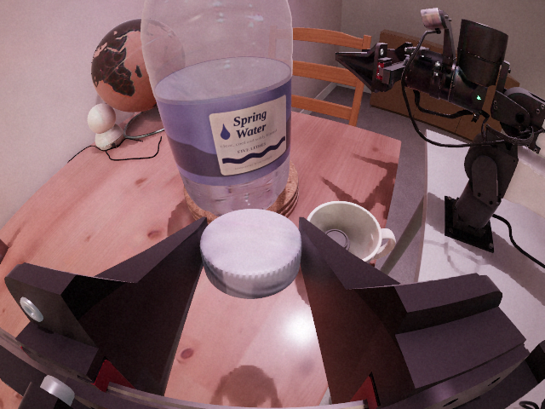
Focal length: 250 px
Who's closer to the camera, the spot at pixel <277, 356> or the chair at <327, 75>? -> Closer: the spot at pixel <277, 356>
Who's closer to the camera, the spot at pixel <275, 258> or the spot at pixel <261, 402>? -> Closer: the spot at pixel <275, 258>
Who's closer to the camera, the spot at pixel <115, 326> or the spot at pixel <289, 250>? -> Closer: the spot at pixel <115, 326>
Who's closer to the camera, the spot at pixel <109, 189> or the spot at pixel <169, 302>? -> Closer: the spot at pixel <169, 302>
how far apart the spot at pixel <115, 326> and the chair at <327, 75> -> Estimated: 98.9 centimetres.
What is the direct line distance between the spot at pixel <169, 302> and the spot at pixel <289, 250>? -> Somewhere around 4.8 centimetres.
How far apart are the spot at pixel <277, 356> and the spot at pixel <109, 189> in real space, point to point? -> 42.8 centimetres
